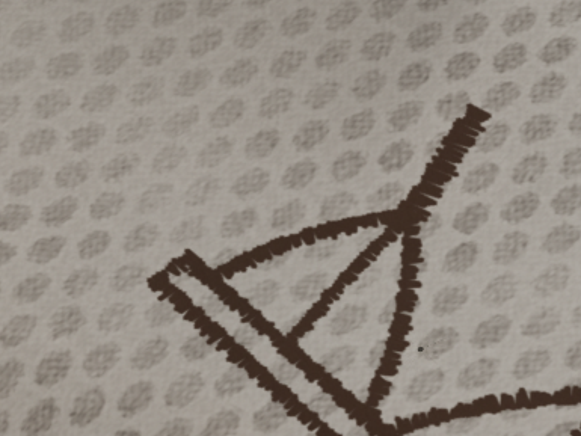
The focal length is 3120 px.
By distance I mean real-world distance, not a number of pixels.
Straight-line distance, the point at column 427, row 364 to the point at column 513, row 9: 1.7 inches.
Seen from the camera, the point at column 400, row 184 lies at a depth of 12.1 inches.
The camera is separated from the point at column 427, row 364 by 11.6 inches.
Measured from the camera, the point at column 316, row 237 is 12.1 inches away.
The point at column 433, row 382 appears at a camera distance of 11.6 inches.
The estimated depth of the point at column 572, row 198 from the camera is 12.0 inches.
